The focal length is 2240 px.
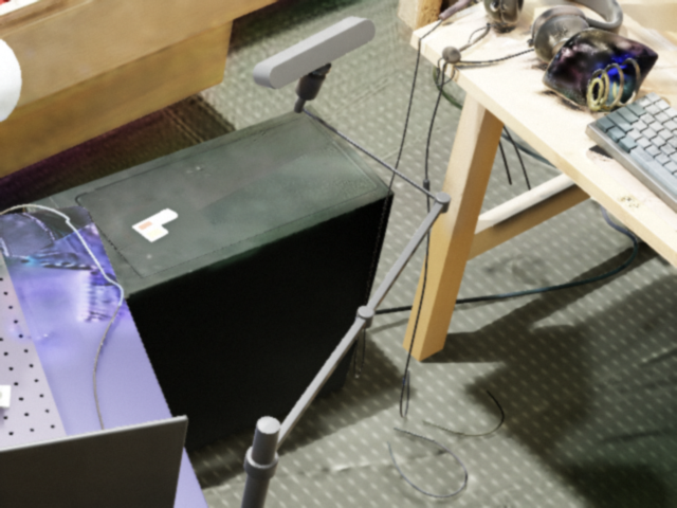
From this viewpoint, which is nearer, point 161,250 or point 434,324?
point 161,250

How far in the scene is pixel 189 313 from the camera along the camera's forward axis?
3.409m

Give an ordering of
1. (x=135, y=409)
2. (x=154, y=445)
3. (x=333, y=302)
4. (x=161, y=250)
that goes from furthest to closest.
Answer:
(x=333, y=302), (x=161, y=250), (x=135, y=409), (x=154, y=445)

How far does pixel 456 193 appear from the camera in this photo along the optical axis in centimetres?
366.0

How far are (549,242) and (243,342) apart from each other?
864mm

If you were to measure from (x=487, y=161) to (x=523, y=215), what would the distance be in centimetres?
24.1

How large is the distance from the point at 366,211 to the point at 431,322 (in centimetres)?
40.1

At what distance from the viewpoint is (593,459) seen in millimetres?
3827

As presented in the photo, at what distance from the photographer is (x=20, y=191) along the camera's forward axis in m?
4.070

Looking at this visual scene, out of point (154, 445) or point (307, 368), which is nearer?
point (154, 445)

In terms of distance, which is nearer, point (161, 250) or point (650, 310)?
point (161, 250)

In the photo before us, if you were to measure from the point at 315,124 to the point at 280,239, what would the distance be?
27.8cm

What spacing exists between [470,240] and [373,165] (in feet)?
1.817

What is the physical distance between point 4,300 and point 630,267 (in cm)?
167.4

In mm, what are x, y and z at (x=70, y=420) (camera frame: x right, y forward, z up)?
(-325, 2718, -202)

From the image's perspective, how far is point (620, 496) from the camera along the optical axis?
377.6 cm

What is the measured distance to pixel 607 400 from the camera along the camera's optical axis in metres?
3.933

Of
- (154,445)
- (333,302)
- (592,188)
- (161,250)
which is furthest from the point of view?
(333,302)

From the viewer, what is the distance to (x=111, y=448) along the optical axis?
7.466ft

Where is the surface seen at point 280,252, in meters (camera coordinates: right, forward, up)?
(-0.089, 3.449, 0.002)

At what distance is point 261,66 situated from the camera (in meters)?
2.714

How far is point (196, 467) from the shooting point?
367.1cm

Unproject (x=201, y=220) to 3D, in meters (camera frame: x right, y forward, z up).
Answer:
(-0.209, 3.420, 0.051)
